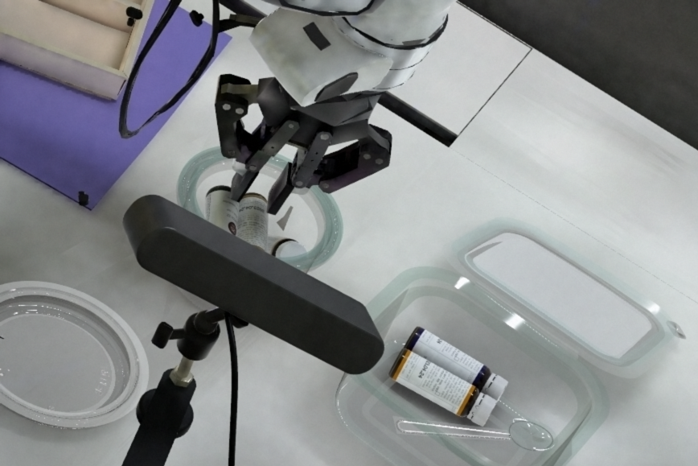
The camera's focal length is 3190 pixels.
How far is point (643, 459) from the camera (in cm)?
233.5
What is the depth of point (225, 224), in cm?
227.4
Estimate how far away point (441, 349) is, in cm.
230.0
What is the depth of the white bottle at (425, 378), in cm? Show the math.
Real span ≈ 6.4 cm
Opposite edges: (394, 361), (473, 404)
Span in the image = √((473 - 394)² + (404 - 361)²) = 90 px
Distance from the camera = focal length · real span / span in the image = 3190 · 6.4 / 90 = 226.8 cm
